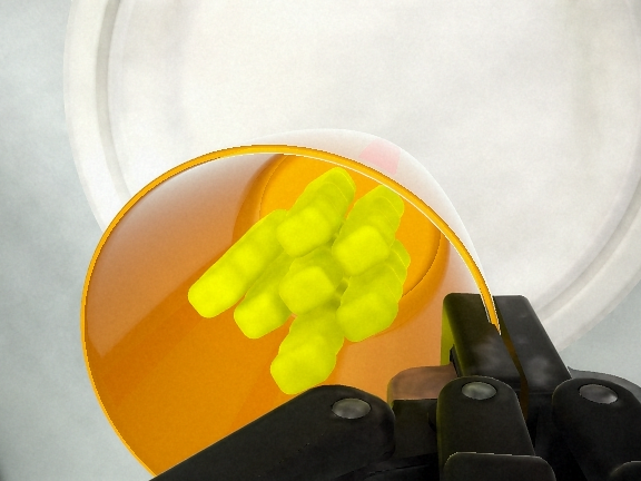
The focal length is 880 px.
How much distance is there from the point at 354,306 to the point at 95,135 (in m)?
0.114

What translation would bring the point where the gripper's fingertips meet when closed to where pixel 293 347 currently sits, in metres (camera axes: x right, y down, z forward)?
(-0.036, 0.003, 0.014)

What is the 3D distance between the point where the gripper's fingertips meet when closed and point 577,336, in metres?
0.094

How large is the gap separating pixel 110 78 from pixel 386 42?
0.269ft

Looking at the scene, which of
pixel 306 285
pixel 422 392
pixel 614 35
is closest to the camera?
pixel 422 392

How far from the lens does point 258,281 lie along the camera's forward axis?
211 millimetres

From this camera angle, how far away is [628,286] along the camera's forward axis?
24.4 centimetres

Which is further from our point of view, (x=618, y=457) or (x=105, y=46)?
(x=105, y=46)

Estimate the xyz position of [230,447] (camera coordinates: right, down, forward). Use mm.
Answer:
(-11, 25, 107)

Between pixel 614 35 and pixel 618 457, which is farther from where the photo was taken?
pixel 614 35

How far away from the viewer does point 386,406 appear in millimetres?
118

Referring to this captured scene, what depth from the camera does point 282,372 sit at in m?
0.181

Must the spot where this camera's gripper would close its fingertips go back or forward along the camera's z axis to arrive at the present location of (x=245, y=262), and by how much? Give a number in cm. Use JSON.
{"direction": "forward", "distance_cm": 3.3}

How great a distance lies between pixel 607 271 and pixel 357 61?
9.2 centimetres

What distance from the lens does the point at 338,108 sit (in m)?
0.260

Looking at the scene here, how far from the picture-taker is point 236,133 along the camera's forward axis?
0.268 meters

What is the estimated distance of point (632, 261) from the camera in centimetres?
24.1

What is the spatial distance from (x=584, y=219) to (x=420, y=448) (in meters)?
0.148

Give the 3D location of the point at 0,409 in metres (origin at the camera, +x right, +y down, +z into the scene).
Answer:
(-0.161, 0.085, 0.436)

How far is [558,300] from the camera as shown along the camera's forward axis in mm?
252

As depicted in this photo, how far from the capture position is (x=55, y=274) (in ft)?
1.330

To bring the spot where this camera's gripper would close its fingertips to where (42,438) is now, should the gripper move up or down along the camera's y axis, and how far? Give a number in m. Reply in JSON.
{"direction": "down", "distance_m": 0.080}

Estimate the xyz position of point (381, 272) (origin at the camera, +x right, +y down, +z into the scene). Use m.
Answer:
(0.014, 0.007, 0.198)

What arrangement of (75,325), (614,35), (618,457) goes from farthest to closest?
(75,325)
(614,35)
(618,457)

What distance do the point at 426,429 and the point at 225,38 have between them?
6.59 inches

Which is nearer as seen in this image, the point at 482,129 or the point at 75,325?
the point at 482,129

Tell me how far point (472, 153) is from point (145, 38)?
0.102 m
